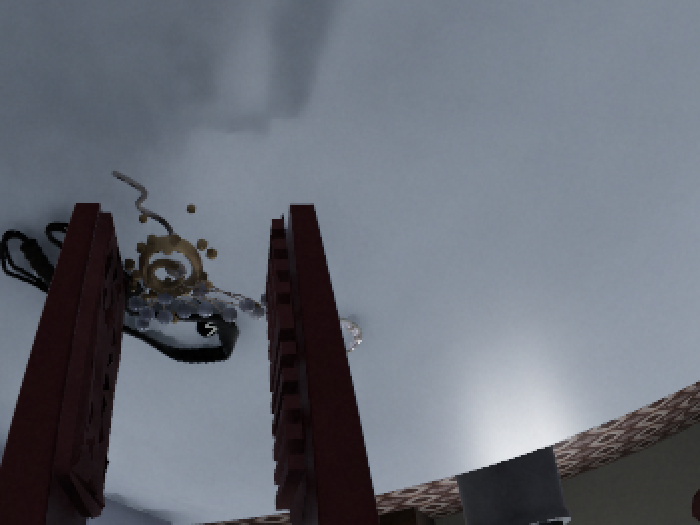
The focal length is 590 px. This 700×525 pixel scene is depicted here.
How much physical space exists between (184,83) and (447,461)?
0.263m

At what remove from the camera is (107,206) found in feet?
0.419

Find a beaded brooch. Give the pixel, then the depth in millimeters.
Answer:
(202, 288), 101 millimeters

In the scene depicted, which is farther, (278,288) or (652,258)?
(652,258)

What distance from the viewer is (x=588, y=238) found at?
16.7 centimetres

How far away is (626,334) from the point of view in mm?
226

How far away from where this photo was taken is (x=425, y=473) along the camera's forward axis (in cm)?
32.2

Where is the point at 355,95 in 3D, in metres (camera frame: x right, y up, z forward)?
(0.001, 0.033, 0.114)

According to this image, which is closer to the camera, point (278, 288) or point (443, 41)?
point (278, 288)

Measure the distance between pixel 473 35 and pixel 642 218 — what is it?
92 millimetres

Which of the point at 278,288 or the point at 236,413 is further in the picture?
the point at 236,413

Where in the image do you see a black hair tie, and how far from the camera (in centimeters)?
(196, 355), 17.8 centimeters

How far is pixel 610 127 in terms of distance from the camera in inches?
5.26

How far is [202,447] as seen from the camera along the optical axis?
0.251 m

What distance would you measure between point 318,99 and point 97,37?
0.045 m

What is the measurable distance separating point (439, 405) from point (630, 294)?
88 mm

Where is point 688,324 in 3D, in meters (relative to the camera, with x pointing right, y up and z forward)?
(0.150, -0.034, 0.236)

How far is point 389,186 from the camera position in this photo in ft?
0.446

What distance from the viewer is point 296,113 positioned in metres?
0.115
